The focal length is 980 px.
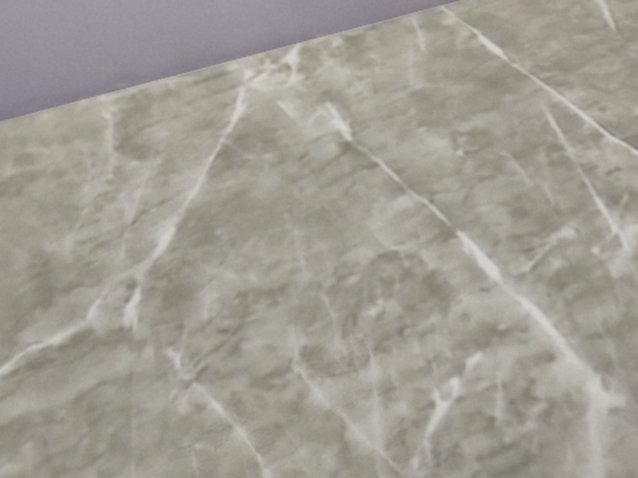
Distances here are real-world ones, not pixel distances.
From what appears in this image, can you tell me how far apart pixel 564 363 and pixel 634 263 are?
0.204 ft

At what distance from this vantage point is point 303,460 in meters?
0.34

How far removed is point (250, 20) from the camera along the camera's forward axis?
51.2 cm

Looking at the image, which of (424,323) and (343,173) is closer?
(424,323)

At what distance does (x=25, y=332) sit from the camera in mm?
391

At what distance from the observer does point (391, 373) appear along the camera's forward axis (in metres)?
0.37

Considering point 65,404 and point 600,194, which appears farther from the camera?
point 600,194

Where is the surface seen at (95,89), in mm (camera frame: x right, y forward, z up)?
(-115, 506, 77)

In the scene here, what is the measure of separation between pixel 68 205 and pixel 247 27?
0.461 ft

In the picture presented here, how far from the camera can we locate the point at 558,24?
1.735ft

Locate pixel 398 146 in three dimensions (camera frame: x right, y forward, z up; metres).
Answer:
(0.037, 0.462, 0.043)

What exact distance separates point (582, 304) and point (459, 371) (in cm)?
6.0

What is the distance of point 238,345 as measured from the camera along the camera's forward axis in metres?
0.38

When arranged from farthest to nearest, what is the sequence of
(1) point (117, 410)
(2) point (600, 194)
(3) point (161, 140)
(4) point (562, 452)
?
(3) point (161, 140), (2) point (600, 194), (1) point (117, 410), (4) point (562, 452)

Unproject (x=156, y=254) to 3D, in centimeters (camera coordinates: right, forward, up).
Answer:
(-7.0, 41.9, -0.7)

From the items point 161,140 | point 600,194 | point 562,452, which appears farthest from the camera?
point 161,140

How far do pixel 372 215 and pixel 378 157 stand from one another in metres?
0.04

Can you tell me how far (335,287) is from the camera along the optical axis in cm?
40.0

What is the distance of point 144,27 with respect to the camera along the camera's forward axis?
19.42 inches

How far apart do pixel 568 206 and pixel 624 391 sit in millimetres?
99

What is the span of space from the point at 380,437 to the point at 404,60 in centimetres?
23.3

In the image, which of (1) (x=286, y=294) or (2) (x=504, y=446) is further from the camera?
(1) (x=286, y=294)

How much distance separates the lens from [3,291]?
1.340ft
